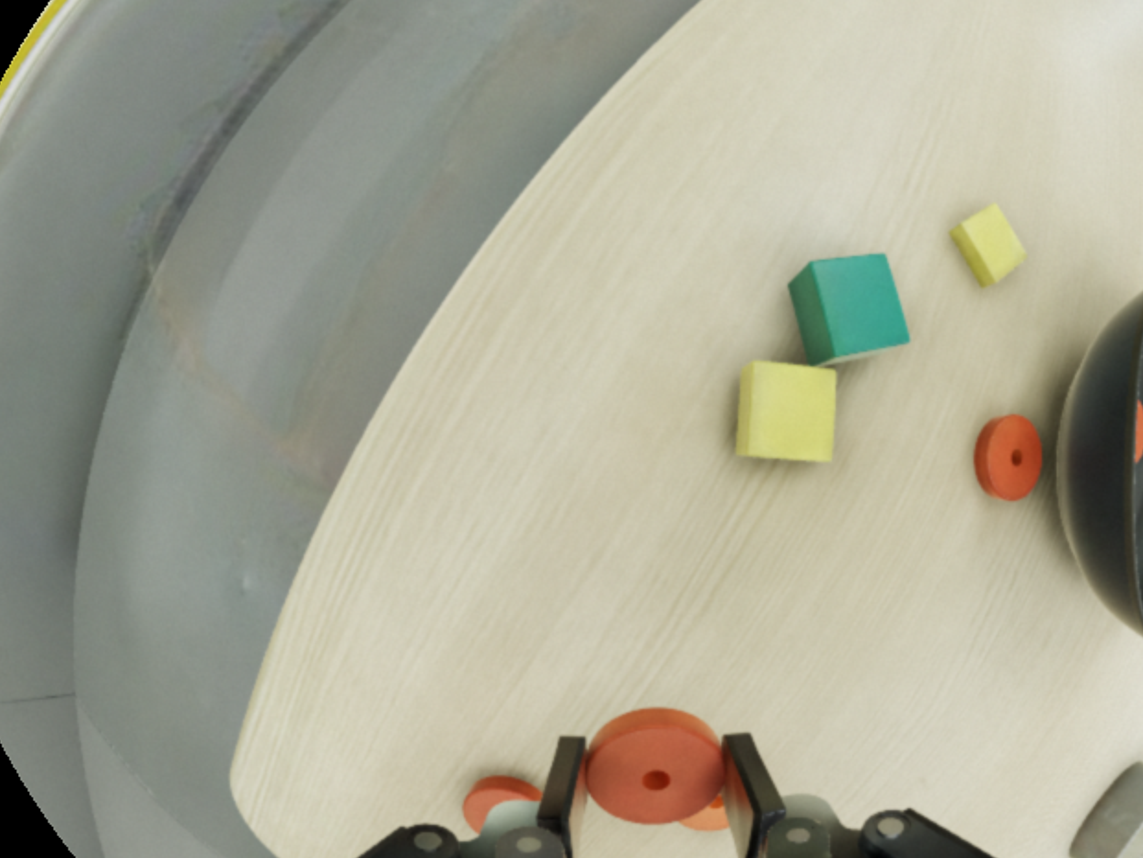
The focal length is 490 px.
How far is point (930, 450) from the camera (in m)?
0.172
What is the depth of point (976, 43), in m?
0.192
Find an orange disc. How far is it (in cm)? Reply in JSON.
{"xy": [1004, 452], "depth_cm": 16.3}
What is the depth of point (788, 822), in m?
0.072
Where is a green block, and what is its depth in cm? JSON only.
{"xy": [864, 302], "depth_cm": 15.0}
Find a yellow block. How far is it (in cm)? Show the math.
Location: (775, 393)
Edges: (738, 408), (835, 414)
Size in the image = √((835 − 738)² + (414 − 408)²) = 97 px
Real size ≈ 3.3 cm
Depth = focal length × real size ÷ size in the image = 490 × 3.3 ÷ 97 = 16.7 cm
